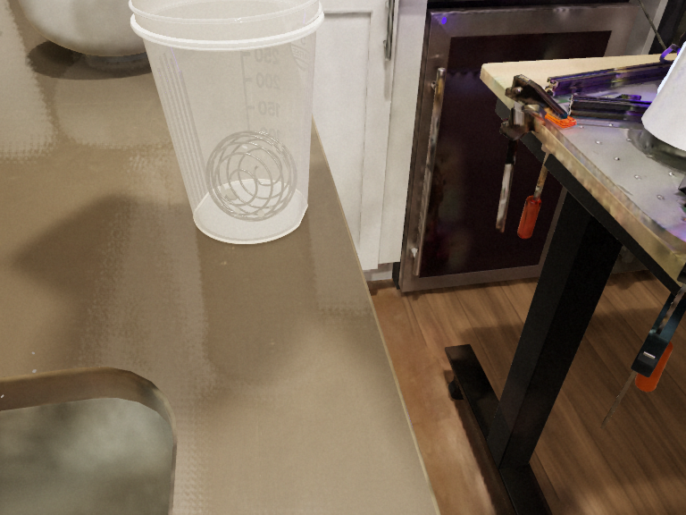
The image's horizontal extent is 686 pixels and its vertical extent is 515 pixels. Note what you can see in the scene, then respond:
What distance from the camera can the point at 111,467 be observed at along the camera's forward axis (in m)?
0.280

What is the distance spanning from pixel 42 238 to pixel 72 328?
8.4 centimetres

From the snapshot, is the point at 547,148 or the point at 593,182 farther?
the point at 547,148

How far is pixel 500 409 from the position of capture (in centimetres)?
101.4

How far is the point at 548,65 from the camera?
860 mm

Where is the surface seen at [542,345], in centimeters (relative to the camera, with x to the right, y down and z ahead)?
(31.0, 13.6, 82.5)

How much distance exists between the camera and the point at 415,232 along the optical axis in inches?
57.83

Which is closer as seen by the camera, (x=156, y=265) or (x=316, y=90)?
(x=156, y=265)

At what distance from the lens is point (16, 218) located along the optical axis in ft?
1.059

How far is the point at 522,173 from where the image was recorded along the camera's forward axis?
4.627ft

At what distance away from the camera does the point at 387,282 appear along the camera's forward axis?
1683 mm

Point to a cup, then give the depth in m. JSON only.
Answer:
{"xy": [230, 132], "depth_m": 0.256}

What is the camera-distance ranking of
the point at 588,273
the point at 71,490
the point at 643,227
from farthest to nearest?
1. the point at 588,273
2. the point at 643,227
3. the point at 71,490

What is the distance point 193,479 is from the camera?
0.645 ft

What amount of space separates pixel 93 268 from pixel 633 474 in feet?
4.241

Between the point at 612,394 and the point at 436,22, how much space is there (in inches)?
39.63

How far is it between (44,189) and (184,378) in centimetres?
19.8

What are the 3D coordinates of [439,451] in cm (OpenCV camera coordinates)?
(22.2, 44.9, 122.9)
